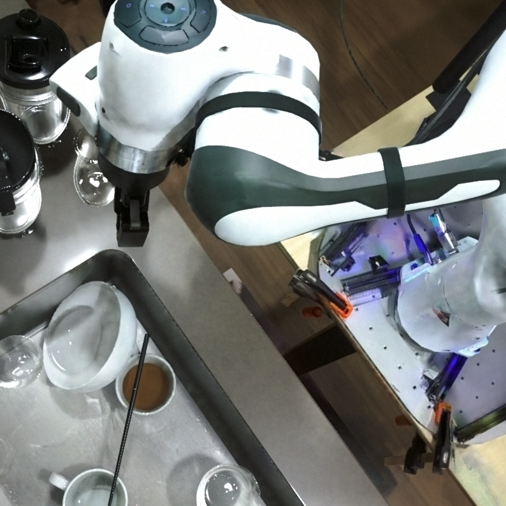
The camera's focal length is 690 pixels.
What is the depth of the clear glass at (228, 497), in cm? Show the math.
Actual size ≈ 8.8 cm
Edge pixels: (196, 497), (260, 497)
Size in the image = 260 - 196 = 64 px
Depth = focal length · actual size / size in the image = 690 · 8.8 / 64 = 94.9 cm
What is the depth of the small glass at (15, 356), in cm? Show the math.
Actual size ≈ 7.6 cm
Edge pixels: (15, 335), (15, 389)
Size in the image = 389 - 335 = 54 px
Depth = focal length · actual size / size in the image = 690 · 7.6 / 54 = 97.1 cm
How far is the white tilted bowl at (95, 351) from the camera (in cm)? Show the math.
Actual size ≈ 16.5 cm
Edge pixels: (69, 391), (111, 285)
Size in the image = √((111 - 69)² + (391 - 285)²) = 114 px
Depth = focal length · actual size / size in the image = 690 · 16.5 / 114 = 99.9 cm
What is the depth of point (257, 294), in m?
1.931
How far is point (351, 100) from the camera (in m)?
2.193
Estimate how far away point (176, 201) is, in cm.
197.2
